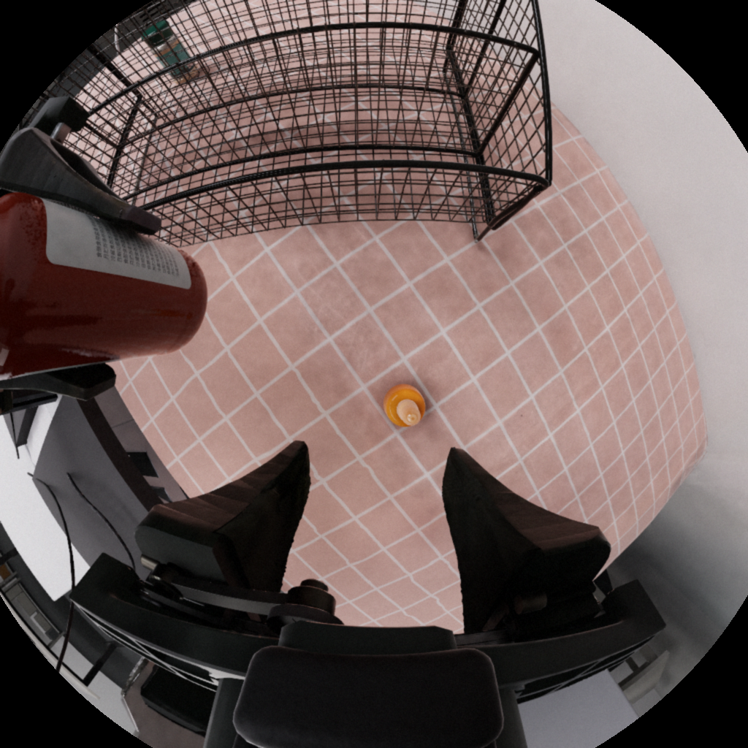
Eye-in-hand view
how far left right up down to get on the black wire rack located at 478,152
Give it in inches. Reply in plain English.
Move 2.9 inches right and 7.0 inches up to align with the black wire rack located at 478,152.

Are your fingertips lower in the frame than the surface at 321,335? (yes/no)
Yes.

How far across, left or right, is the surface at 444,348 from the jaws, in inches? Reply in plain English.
Probably 2.0 inches right.

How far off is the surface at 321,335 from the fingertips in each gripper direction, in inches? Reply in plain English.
1.9 inches left, 1.1 inches up and 5.2 inches forward.

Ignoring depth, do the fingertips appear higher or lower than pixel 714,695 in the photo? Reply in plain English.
The fingertips are higher in the photo.

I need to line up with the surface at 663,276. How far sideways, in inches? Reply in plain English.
That's 13.8 inches right.

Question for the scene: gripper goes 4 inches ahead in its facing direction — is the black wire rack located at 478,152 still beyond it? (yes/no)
Yes.

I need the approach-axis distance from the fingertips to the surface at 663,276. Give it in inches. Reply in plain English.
6.7 inches or so.

